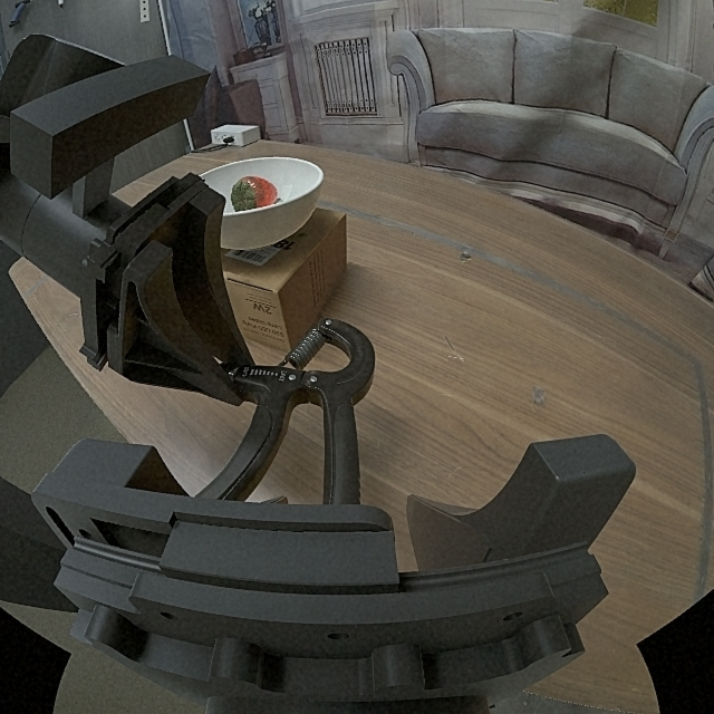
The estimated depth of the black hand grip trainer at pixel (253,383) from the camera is 21 cm.
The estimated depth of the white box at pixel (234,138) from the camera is 80 cm.
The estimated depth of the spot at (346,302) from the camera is 41 cm.
